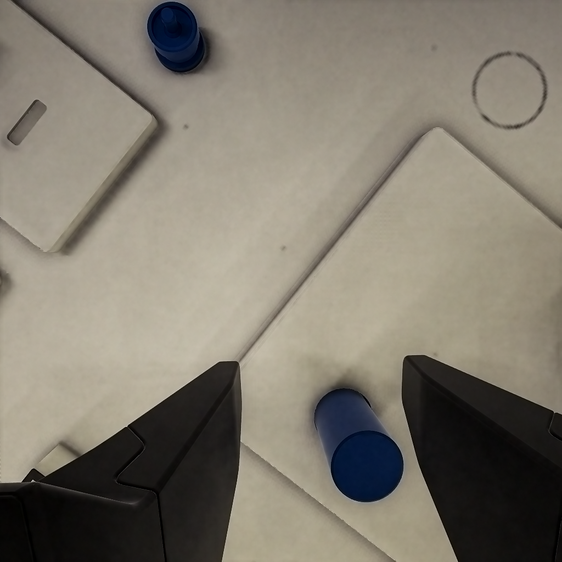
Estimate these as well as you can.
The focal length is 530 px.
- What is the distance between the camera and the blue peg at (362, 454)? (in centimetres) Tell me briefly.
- I'd estimate 11.6 cm.
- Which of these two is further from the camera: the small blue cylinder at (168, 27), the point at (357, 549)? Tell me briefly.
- The point at (357, 549) is more distant.
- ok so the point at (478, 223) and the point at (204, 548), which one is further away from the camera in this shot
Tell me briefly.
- Farther: the point at (478, 223)
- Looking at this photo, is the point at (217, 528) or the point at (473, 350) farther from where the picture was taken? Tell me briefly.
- My answer is the point at (473, 350).
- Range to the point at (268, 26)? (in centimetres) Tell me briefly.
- It's about 15.9 cm away.
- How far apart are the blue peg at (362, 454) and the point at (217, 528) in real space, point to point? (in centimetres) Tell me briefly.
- 4.5 cm
